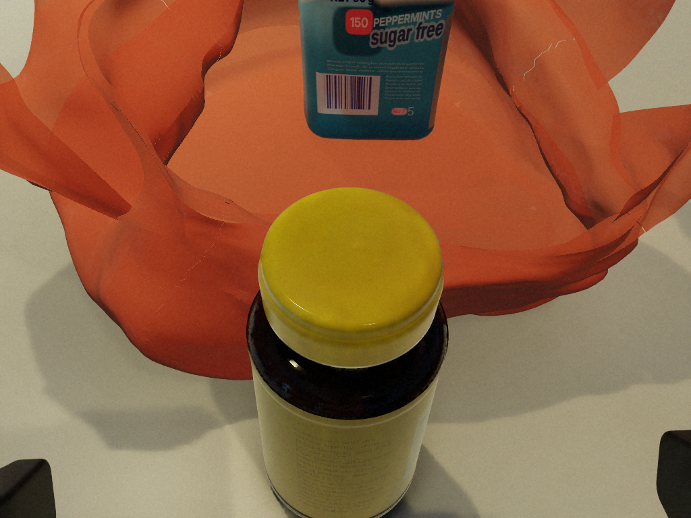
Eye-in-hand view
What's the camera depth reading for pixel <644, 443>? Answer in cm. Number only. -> 26.0
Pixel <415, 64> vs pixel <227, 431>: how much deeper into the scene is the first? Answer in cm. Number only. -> 4.4
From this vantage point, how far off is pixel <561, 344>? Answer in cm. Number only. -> 28.2
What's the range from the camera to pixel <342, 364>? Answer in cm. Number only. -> 16.5
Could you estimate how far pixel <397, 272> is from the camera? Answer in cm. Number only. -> 16.3
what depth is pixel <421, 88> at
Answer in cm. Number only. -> 31.2
